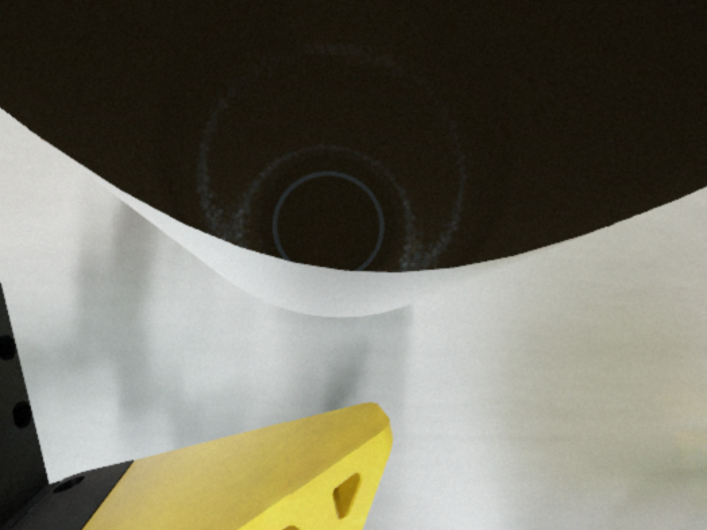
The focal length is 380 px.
How much distance separates the camera from the spot at pixel (157,158) in metres? Round it. Digits only. Answer: 0.06
How far away from the viewer does the spot at pixel (310,259) sit in metres? Round it. Digits only. Answer: 0.17
Of the spot at pixel (503,100) and the spot at pixel (248,135), which lies nearer to the camera? Answer: spot at pixel (503,100)
The spot at pixel (503,100) to the spot at pixel (108,91), how far in metres? Round it. Digits only. Answer: 0.06
